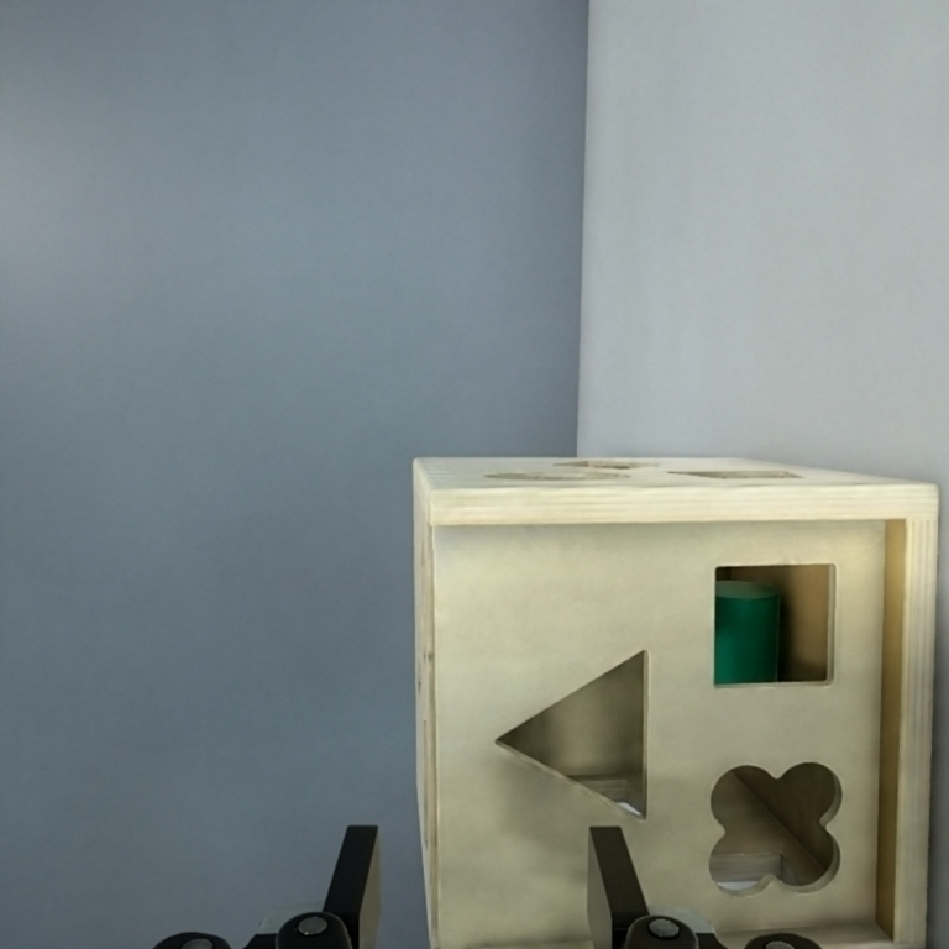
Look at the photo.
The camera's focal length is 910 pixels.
To reach the wooden shape sorter seen at (599,482), the hand has to go right.
For the fingertips to be even with the wooden shape sorter seen at (599,482), the arm must advance 5.6 cm.
The gap from the gripper tips to the surface at (522,531) is around 8.6 cm.
The along-axis distance from the fingertips to the surface at (842,545) works out to 5.9 cm.
Pointing the TCP at the wooden shape sorter seen at (599,482) means moving it in the image up.
The separation between the fingertips and the surface at (459,473) measures 12.1 cm.
